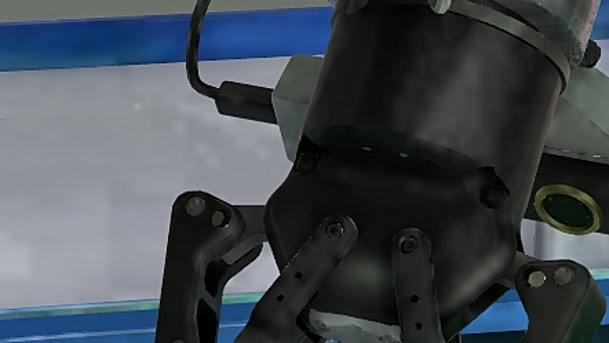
the blue tray at pixel column 65, row 44 vs the spot at column 310, row 167 farther: the blue tray at pixel column 65, row 44
farther from camera (the spot at column 205, row 113 vs the spot at column 540, row 233): the spot at column 205, row 113
camera-to-spot at column 560, row 152 distance: 1022 mm
the spot at column 19, row 230 range from camera: 1208 mm
farther target (the spot at column 342, row 157, the spot at column 141, row 124): the spot at column 141, row 124
